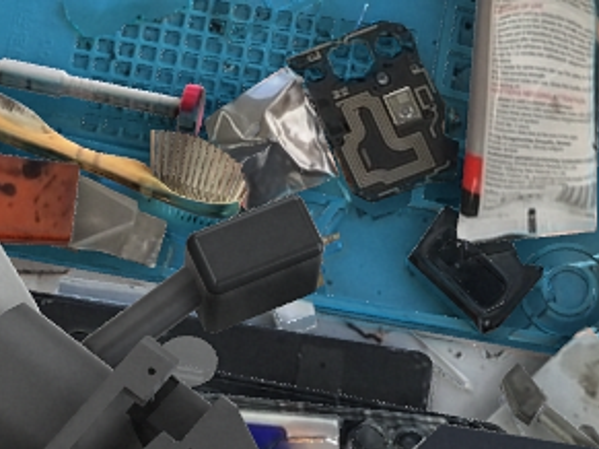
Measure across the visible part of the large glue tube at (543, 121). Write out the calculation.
Real span ≈ 5.1 cm
Edges: (467, 119), (598, 123)
Span in the image = √((598 − 467)² + (123 − 119)²) = 131 px
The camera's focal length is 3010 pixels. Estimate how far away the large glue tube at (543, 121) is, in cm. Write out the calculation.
Distance from the camera = focal length × real span / span in the image = 3010 × 5.1 / 131 = 117.2 cm
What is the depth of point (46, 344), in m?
0.953
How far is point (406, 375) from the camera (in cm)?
111.9
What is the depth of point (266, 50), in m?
1.151
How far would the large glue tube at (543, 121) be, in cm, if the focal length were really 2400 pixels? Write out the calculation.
Distance from the camera = focal length × real span / span in the image = 2400 × 5.1 / 131 = 93.4 cm
